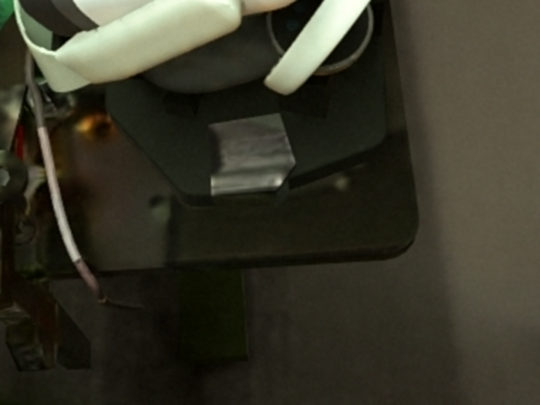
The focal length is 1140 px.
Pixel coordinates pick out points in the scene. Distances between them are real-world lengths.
A straight line from the spot at (186,44) to the spot at (289,115) would be 157 mm long.
A straight line from the spot at (183,333) to the spot at (192,19) would be 815 mm long.
A straight line from the spot at (41,189) to the spot at (342,67) would be 188 mm long.
The picture puts the spot at (173,43) at a depth of 468 mm.
Looking at the spot at (192,19) and the spot at (183,333), what sits nearer the lens is the spot at (192,19).
